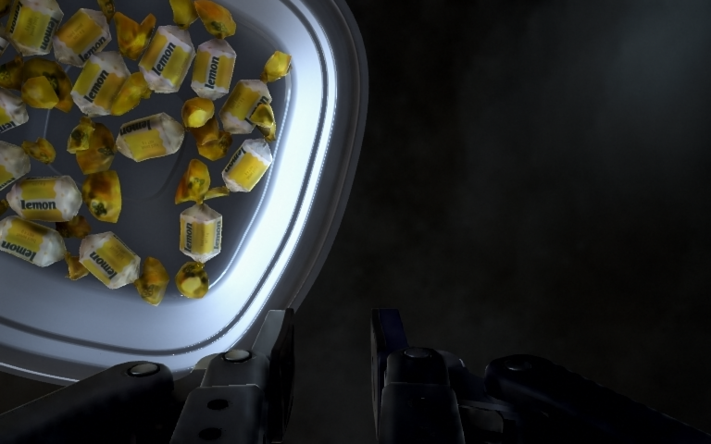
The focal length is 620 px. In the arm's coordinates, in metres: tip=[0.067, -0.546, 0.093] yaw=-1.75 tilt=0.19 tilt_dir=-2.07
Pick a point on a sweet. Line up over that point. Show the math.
Sweet: pixel (199, 228)
Where the gripper would land: (309, 275)
Offset right in the picture ≈ -0.042 m
Offset up in the picture ≈ 0.011 m
Picture right, in the arm's axes = (cos(yaw), sin(yaw)) = (cos(-1.75), sin(-1.75)) = (-0.178, -0.984)
Picture up, in the arm's axes = (-sin(yaw), cos(yaw)) = (0.984, -0.178)
Move = offset right * picture right + offset up * picture up = -0.042 * (-0.178, -0.984) + 0.011 * (0.984, -0.178) = (0.018, 0.039) m
Goal = tip + move = (0.067, -0.546) + (0.018, 0.039) = (0.085, -0.507) m
Length of the move = sqrt(0.018^2 + 0.039^2) = 0.043 m
Already lined up (within 0.02 m)? 0.043 >= 0.02, so no
